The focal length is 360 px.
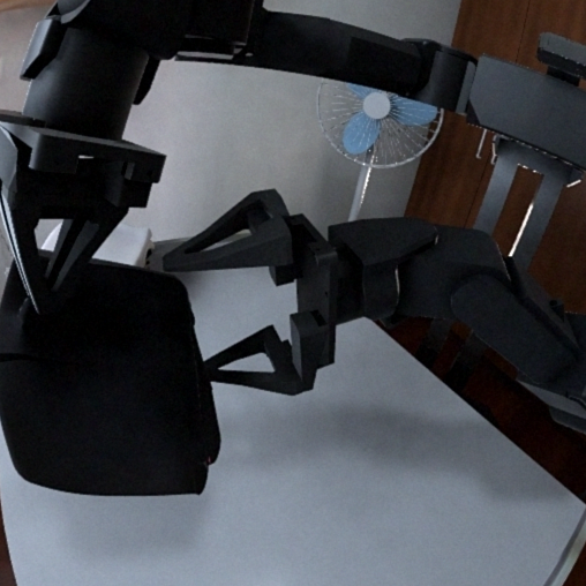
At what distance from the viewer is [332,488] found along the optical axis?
0.34 m

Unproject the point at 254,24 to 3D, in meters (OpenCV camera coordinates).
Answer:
(-0.042, -0.252, 0.268)

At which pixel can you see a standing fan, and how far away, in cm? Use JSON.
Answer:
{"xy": [377, 110], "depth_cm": 95.4}

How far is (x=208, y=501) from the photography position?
31.1 centimetres

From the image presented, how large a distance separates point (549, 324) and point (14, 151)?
1.220 feet

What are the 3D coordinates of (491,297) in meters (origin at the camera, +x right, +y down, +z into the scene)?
(0.146, 0.005, 0.233)

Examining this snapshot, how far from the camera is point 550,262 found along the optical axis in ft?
4.04

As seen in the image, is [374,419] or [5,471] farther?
[374,419]

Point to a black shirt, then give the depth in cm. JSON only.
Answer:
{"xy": [89, 375], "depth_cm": 17.9}

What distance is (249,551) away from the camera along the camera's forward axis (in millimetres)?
273

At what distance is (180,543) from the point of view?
0.27 meters

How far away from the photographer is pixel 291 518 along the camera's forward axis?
1.014ft

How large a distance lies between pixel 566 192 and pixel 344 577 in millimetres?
1517

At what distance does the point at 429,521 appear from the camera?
313mm

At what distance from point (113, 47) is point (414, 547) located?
453 mm

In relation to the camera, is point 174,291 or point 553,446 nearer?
point 174,291

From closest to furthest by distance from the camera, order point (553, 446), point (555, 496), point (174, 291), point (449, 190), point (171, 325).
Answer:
point (171, 325) → point (174, 291) → point (555, 496) → point (553, 446) → point (449, 190)

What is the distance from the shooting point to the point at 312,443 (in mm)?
391

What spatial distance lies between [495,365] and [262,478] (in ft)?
5.28
